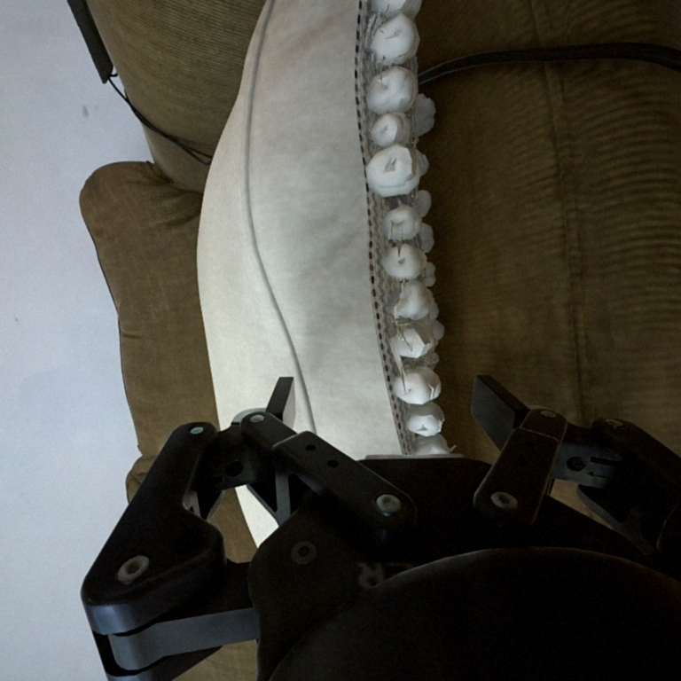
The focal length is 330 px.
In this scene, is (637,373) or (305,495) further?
(637,373)

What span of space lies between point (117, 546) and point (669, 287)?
18.8 centimetres

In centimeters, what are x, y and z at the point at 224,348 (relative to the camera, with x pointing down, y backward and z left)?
(0.6, -24.0, 8.4)

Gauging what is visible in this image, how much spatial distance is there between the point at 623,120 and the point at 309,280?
0.452ft

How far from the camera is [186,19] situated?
0.304 metres

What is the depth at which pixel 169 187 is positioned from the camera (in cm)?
64.9

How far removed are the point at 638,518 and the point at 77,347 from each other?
1.152 m

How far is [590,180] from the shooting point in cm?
12.9

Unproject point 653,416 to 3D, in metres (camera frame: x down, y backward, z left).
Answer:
(0.029, -0.127, -0.120)

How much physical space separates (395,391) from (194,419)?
2.089 feet

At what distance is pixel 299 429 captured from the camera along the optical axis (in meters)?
0.181

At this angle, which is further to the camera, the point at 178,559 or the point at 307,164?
the point at 307,164

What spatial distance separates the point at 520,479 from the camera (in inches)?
3.09

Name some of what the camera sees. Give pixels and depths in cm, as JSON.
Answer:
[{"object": "black cable", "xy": [588, 52], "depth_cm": 11.8}]

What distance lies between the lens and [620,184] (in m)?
0.126

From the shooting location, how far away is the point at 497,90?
0.147 meters

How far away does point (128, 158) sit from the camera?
96.2cm

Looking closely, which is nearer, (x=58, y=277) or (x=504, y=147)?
(x=504, y=147)
